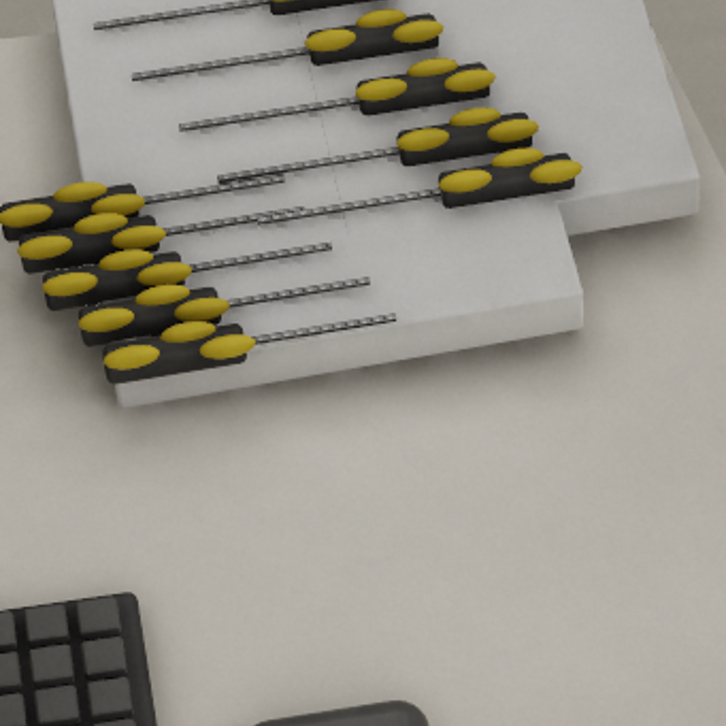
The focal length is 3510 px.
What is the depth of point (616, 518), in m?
1.365
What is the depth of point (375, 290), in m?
1.398
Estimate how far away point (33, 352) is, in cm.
140.5
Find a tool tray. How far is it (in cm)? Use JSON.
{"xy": [484, 262], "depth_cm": 140.9}
